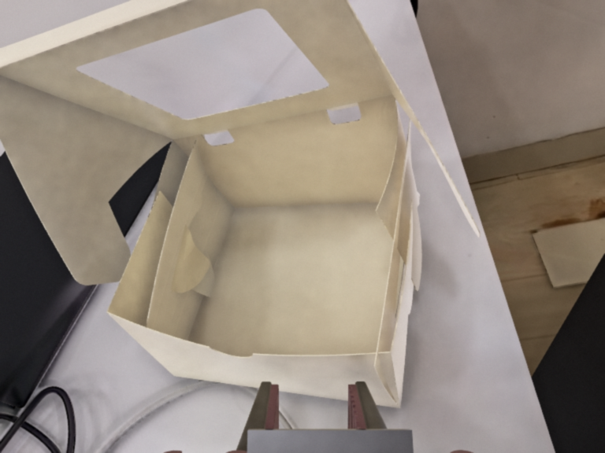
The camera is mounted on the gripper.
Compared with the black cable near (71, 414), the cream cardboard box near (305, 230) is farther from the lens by 5.1 centimeters.
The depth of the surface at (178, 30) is 17.1 centimeters.
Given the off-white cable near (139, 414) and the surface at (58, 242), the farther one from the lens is the off-white cable near (139, 414).
